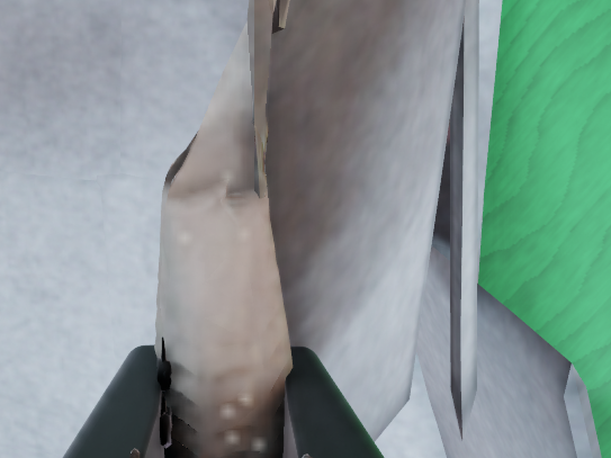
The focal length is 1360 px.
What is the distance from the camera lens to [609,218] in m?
0.28

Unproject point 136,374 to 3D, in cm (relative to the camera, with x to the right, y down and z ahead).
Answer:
(-1.6, 1.4, 12.7)

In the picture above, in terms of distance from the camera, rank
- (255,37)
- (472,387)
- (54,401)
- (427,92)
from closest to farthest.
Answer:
1. (255,37)
2. (427,92)
3. (472,387)
4. (54,401)

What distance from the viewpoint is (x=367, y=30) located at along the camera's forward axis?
154mm

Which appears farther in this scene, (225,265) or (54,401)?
(54,401)

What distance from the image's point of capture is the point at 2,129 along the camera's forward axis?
11.82 inches

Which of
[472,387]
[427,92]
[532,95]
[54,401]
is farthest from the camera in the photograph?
[54,401]

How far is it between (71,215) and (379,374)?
0.441ft

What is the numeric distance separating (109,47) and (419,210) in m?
0.12

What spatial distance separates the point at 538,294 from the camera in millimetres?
290

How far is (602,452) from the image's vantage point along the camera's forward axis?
0.30 meters

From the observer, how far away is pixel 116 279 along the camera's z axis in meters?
0.30

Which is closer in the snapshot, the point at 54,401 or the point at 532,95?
the point at 532,95

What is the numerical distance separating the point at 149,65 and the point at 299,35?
151 mm

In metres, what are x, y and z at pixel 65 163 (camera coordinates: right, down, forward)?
(-0.053, -0.014, 0.299)

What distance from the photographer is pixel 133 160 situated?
0.30m

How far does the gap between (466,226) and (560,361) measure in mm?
32

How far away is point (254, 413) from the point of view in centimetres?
12.3

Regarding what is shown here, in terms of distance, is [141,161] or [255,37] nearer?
[255,37]

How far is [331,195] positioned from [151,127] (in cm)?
14.0

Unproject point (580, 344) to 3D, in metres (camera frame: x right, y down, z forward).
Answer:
(0.058, 0.025, 0.292)

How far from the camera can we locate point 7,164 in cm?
30.3
